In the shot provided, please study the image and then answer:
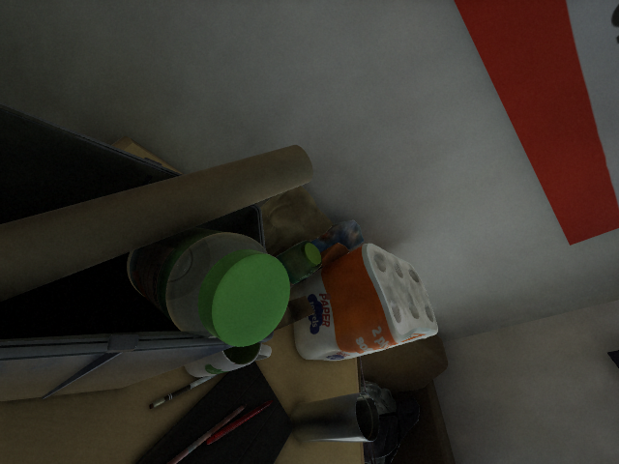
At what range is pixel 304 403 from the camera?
23.05 inches

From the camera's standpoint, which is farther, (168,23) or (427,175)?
(427,175)

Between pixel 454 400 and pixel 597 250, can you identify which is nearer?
pixel 597 250

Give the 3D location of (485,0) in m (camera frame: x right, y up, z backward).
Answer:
(0.293, 0.387, -0.415)

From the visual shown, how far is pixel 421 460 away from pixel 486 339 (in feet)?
2.070

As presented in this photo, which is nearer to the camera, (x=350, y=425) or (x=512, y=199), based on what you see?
(x=350, y=425)

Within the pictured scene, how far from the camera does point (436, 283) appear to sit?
994 millimetres

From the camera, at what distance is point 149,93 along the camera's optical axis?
1.807 ft

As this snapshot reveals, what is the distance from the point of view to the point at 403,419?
1.148m

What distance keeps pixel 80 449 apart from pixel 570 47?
1.011m

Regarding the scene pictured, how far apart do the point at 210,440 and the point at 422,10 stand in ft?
2.708

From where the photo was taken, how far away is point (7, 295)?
0.484 ft

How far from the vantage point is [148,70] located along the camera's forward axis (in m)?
0.519

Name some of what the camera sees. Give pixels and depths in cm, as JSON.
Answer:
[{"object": "tablet", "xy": [209, 412], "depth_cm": 45.3}, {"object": "red pen", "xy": [241, 420], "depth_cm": 47.6}, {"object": "silver steel tumbler", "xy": [354, 420], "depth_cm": 46.3}, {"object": "brown cardboard roll", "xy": [126, 228], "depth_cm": 17.1}, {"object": "orange white paper roll pack", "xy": [360, 281], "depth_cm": 59.6}]

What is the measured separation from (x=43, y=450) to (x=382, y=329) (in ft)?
1.777

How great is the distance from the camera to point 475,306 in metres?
1.100

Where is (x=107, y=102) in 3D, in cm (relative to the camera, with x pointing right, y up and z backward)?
(-46.2, 29.6, -57.1)

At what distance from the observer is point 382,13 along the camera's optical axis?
0.435 metres
